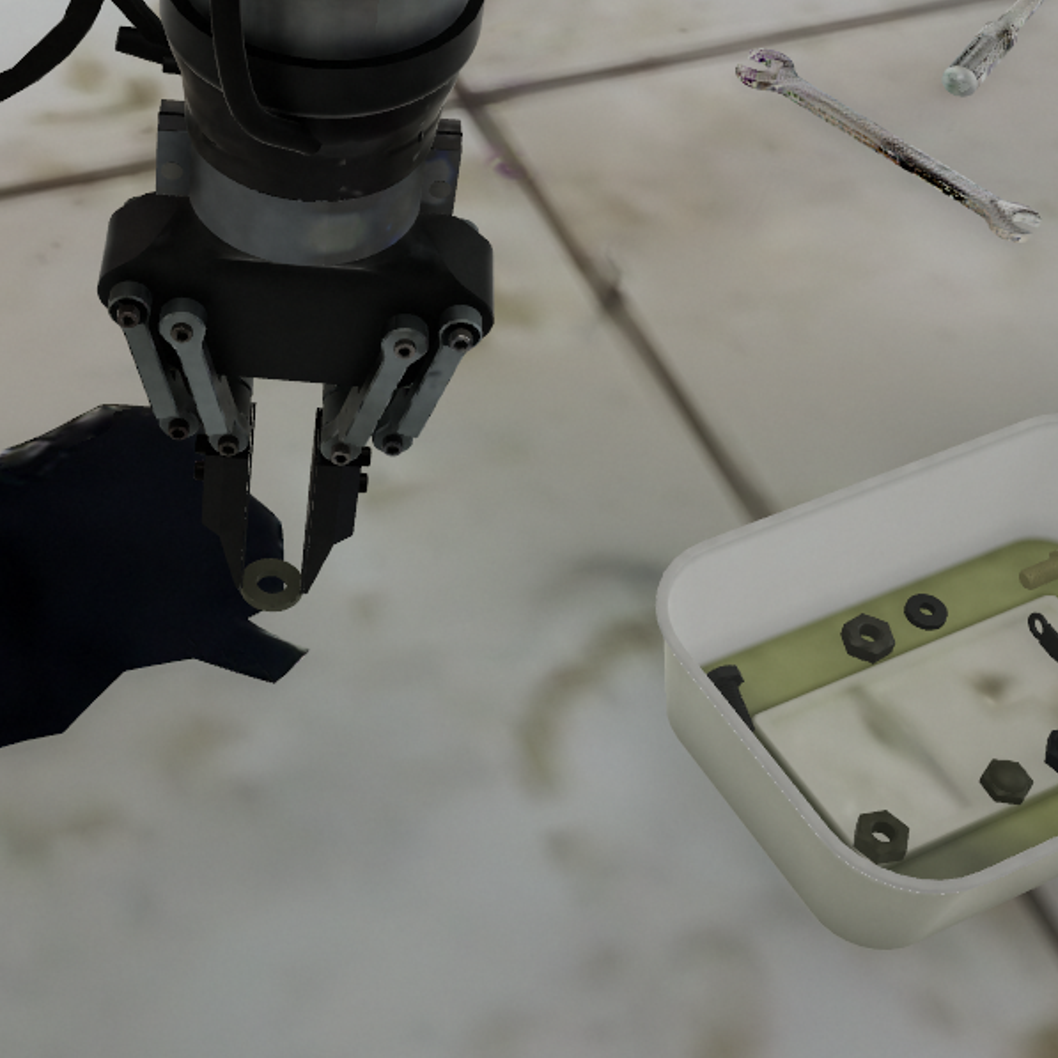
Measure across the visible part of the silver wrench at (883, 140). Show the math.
Physical span ≈ 11.8 cm
Endpoints: (765, 70), (1017, 221)
Apparent span = sqrt((1017 - 765)^2 + (221 - 70)^2) = 294 px
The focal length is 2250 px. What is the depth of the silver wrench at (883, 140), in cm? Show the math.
Distance = focal length * physical span / apparent span = 2250 * 11.8 / 294 = 90.3 cm
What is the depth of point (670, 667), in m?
0.649
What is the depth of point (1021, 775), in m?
0.650
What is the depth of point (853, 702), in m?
0.677
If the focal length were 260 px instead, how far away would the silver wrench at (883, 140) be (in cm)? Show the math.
Distance = focal length * physical span / apparent span = 260 * 11.8 / 294 = 10.4 cm
